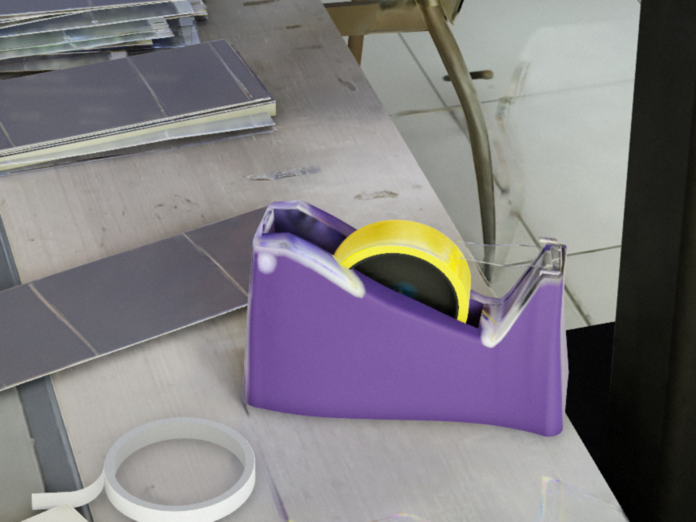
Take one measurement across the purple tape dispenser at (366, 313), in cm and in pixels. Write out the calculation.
Actual size ≈ 19.5 cm
Edge pixels: (247, 303), (565, 330)
Size in pixels = √((565 - 247)² + (330 - 303)²) = 319 px
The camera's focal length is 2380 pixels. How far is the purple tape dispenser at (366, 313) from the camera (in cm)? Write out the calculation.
Distance = focal length × actual size / size in pixels = 2380 × 19.5 / 319 = 145.5 cm
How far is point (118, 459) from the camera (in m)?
1.423
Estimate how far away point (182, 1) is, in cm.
189.8
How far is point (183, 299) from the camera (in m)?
1.568
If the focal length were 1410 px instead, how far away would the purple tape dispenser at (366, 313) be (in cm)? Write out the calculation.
Distance = focal length × actual size / size in pixels = 1410 × 19.5 / 319 = 86.2 cm
